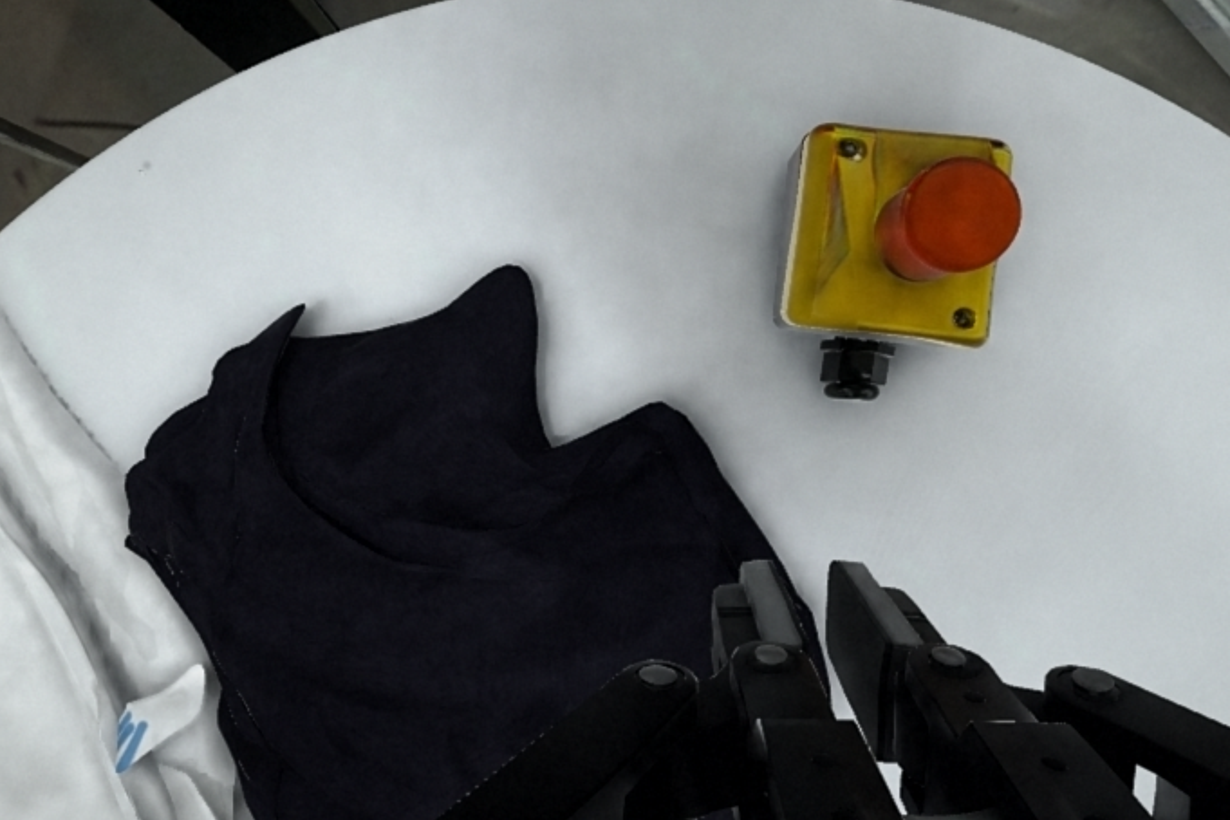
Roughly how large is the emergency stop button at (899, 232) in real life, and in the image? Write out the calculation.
Actual size ≈ 10.1 cm
Edge pixels: (885, 384), (910, 130)
Apparent size = sqrt((910 - 885)^2 + (384 - 130)^2) = 255 px
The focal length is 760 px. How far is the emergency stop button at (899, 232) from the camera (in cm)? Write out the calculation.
Depth = focal length * actual size / apparent size = 760 * 10.1 / 255 = 30.1 cm
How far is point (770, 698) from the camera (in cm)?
10.6
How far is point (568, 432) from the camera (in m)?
0.333
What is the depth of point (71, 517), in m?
0.321
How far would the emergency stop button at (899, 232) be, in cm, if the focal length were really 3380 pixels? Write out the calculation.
Depth = focal length * actual size / apparent size = 3380 * 10.1 / 255 = 133.9 cm
